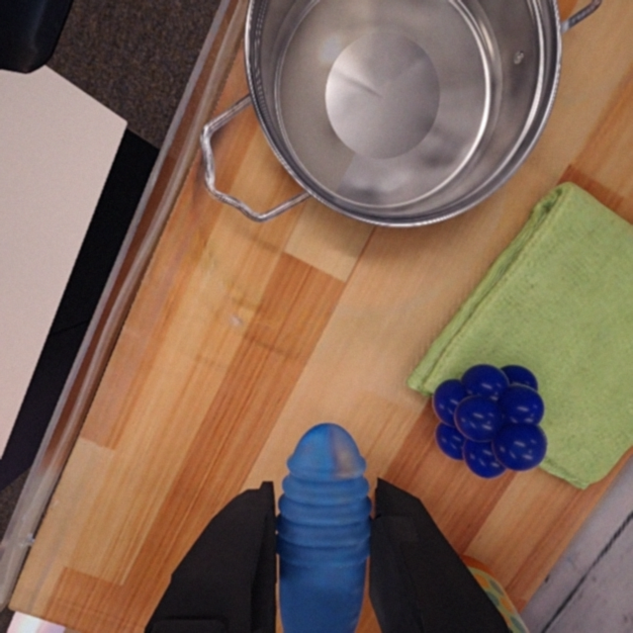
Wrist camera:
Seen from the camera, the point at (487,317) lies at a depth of 0.149 m.
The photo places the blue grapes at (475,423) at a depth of 0.129 m.
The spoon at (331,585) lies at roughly 0.088 m from the camera.
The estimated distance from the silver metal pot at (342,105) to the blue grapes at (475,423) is 0.128 m.
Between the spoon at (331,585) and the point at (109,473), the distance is 0.127 m.
